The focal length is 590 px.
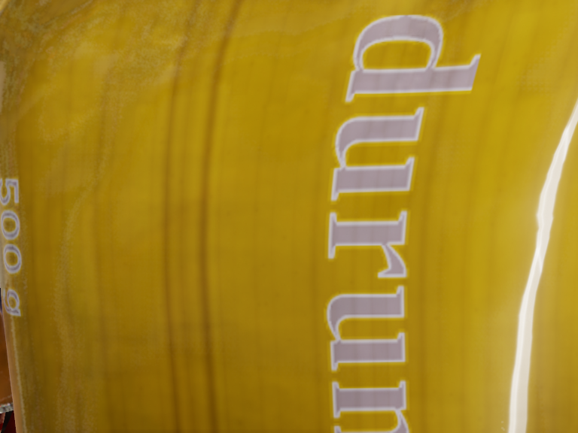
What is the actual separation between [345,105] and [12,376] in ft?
0.148

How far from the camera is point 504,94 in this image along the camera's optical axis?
53 millimetres

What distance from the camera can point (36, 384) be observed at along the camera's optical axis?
0.200 feet

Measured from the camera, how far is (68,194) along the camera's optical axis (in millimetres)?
56

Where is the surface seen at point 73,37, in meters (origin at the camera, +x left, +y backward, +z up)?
(0.019, -0.054, 0.016)

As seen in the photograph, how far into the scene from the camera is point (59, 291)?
2.29 inches

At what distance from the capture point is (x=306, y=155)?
0.054m

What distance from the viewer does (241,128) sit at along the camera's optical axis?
5.4 cm

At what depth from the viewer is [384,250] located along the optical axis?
0.055 meters

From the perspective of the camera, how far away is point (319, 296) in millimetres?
56

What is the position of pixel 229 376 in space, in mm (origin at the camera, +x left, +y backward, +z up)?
(6, -57, -15)

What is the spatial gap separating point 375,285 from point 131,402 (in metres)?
0.027

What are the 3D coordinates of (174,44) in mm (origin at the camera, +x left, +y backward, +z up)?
(10, -53, 15)

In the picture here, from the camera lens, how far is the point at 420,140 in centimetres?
5.3

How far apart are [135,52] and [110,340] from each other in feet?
0.090

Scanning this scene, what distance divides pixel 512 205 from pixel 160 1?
0.037m

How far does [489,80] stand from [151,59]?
1.18 inches
